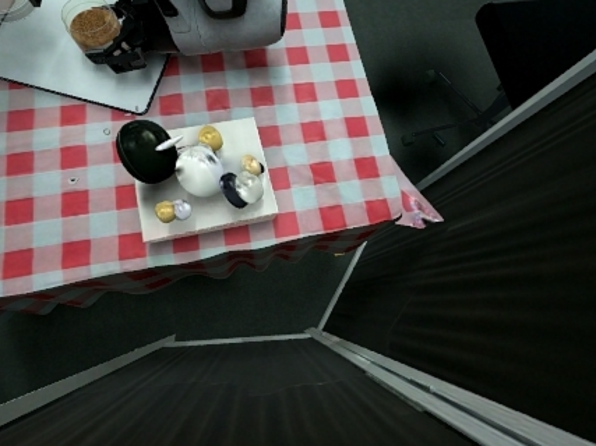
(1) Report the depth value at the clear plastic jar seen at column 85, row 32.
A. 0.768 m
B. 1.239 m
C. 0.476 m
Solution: C.
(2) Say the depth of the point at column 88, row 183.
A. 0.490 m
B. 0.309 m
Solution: A.
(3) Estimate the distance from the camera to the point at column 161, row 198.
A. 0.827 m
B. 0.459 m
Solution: B.
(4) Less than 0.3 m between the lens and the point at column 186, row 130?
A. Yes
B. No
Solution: B.
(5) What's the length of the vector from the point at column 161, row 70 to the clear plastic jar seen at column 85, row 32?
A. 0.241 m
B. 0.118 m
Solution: B.
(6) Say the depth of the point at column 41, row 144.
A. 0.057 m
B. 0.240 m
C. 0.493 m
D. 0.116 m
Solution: C.
